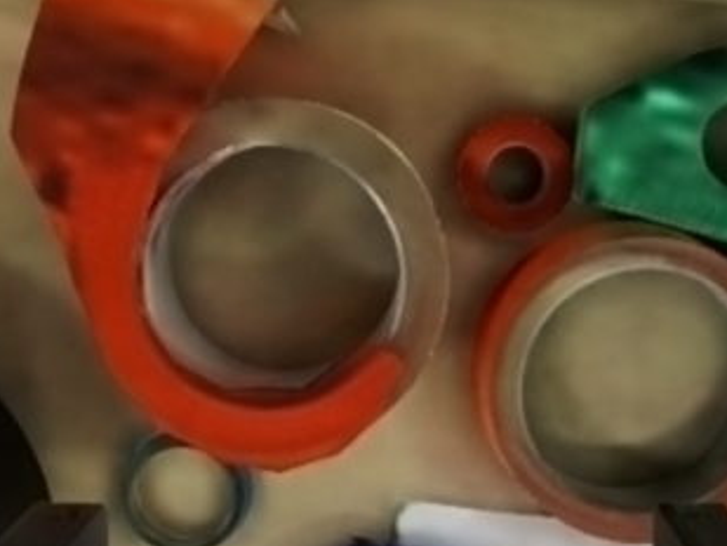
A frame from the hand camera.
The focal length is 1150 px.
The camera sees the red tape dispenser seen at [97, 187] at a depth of 29.4 cm.
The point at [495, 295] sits 34.2 cm from the camera.
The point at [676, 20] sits 33.3 cm from the camera.
